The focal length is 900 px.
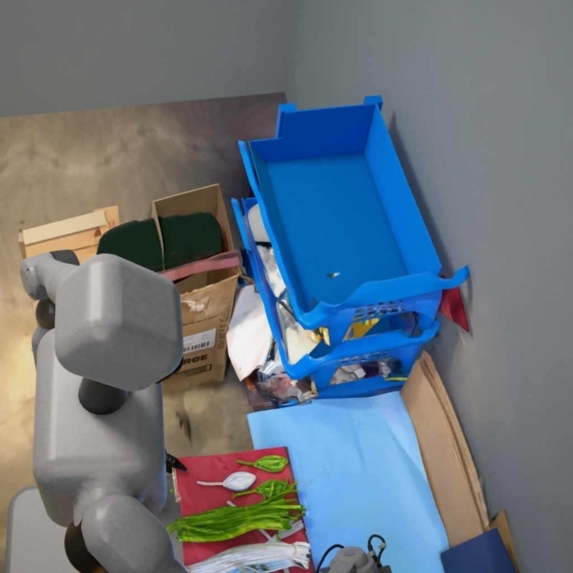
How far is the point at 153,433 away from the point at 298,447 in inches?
33.17

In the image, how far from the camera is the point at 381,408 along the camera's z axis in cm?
224.1

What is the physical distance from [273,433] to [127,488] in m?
0.87

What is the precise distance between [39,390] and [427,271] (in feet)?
3.17

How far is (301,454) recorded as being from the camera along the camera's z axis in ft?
7.08

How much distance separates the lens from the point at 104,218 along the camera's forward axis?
8.816 ft

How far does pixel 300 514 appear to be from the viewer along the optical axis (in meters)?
2.03

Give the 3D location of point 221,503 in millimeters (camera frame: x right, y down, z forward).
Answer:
(-149, 496, 2054)

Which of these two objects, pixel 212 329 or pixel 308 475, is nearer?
pixel 308 475

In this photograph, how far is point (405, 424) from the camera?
7.267 feet

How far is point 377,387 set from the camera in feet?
7.56

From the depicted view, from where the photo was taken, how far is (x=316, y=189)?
2.28m

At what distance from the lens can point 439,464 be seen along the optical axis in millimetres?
2112

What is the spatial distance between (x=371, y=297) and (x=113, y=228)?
2.678 ft

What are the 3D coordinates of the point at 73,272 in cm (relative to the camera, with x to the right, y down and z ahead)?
(-27.2, -1.8, 114.8)

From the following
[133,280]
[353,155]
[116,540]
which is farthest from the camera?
[353,155]

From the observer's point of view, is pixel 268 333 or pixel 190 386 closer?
pixel 268 333
